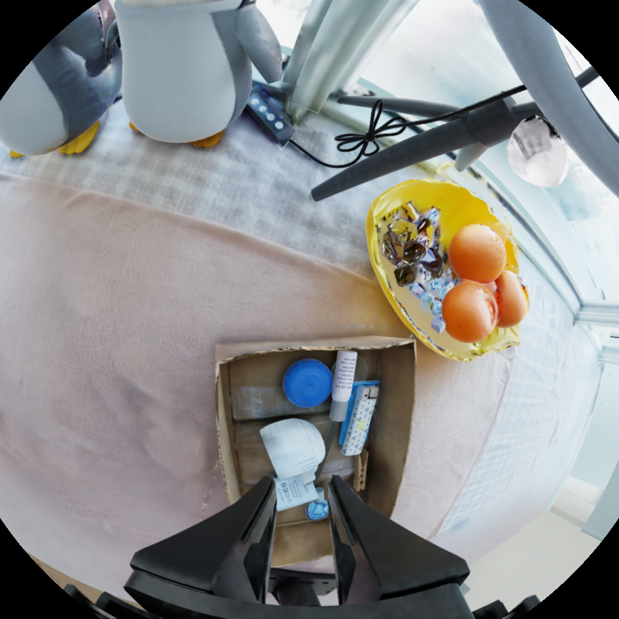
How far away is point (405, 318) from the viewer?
0.22m

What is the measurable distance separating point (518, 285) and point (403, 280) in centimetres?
16.0

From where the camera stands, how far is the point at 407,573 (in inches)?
1.19

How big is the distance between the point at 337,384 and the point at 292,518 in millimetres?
206

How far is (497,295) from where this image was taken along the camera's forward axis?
0.26 meters

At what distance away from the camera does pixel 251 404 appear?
24.0cm

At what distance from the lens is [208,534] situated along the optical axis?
4.6 centimetres

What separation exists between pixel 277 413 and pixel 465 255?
26.5 cm

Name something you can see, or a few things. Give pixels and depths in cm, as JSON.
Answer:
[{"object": "small penguin plush", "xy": [171, 81], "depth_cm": 12.0}, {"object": "white patterned lighter", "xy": [358, 435], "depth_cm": 25.2}, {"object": "ring light", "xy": [537, 163], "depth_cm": 10.0}, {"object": "round blue container", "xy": [317, 379], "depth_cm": 24.3}, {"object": "orange ball", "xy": [471, 305], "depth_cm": 23.5}]

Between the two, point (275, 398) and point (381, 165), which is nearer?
point (381, 165)

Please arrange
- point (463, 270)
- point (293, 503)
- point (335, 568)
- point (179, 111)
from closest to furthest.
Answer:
point (335, 568), point (179, 111), point (293, 503), point (463, 270)

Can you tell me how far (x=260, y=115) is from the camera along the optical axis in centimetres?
21.7

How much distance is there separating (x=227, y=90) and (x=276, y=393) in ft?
0.94

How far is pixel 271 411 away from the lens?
0.806 feet

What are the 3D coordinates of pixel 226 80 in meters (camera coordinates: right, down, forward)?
(-0.067, -0.186, 0.142)

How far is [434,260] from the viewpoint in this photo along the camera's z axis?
26.6 centimetres

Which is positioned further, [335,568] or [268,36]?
[268,36]

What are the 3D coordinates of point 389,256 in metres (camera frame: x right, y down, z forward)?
(0.080, -0.053, 0.244)
